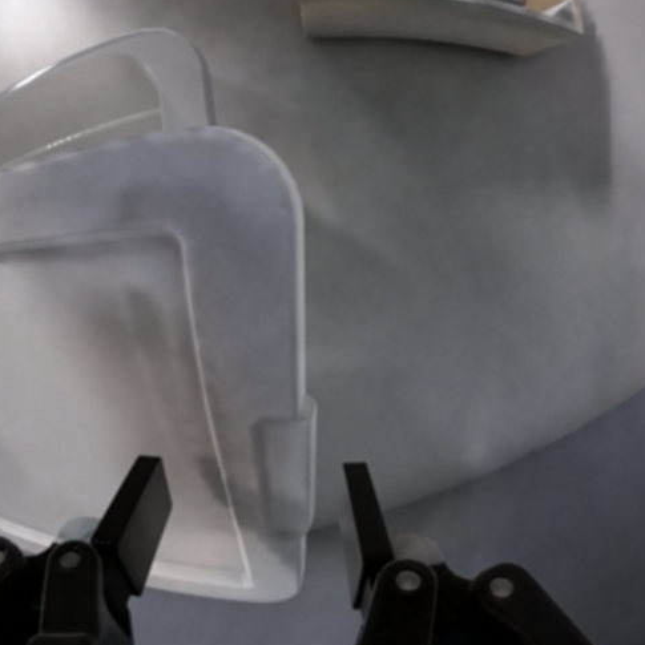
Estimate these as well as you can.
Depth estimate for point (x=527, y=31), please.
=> Approx. 11.0 cm.
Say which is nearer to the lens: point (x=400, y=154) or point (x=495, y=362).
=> Point (x=400, y=154).
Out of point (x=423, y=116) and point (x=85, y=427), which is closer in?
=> Point (x=85, y=427).
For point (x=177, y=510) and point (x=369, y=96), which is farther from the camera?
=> Point (x=369, y=96).
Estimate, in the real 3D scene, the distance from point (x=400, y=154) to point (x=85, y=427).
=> Approx. 19.7 cm.
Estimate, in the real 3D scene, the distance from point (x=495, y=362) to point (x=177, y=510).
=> Approx. 22.3 cm.
